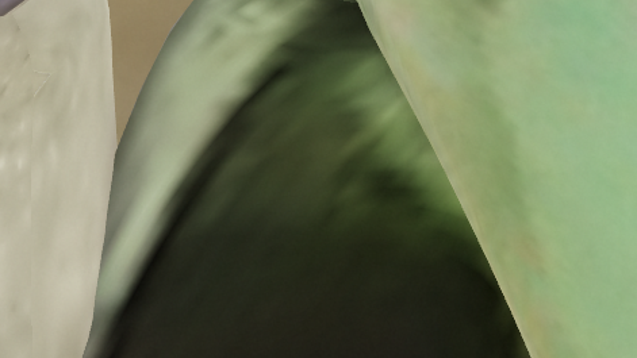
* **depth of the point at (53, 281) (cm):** 25
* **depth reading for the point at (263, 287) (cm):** 28
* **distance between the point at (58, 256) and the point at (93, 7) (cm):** 3
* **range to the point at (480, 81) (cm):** 28
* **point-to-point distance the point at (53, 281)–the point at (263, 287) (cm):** 4
